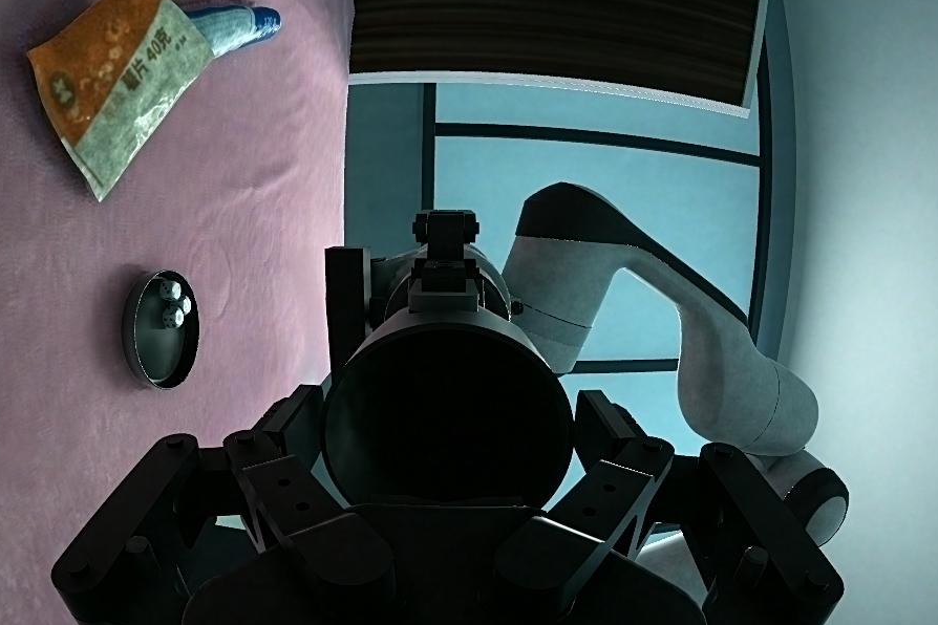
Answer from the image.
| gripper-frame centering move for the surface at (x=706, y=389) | right: 24.3 cm and down: 9.4 cm |
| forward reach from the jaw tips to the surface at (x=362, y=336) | 13.4 cm |
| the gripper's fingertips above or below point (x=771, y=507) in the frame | above |
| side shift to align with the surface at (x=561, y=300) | right: 8.8 cm |
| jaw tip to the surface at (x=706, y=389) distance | 34.0 cm |
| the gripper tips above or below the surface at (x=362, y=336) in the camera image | below |
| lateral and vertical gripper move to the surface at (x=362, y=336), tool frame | left: 5.8 cm and down: 1.2 cm |
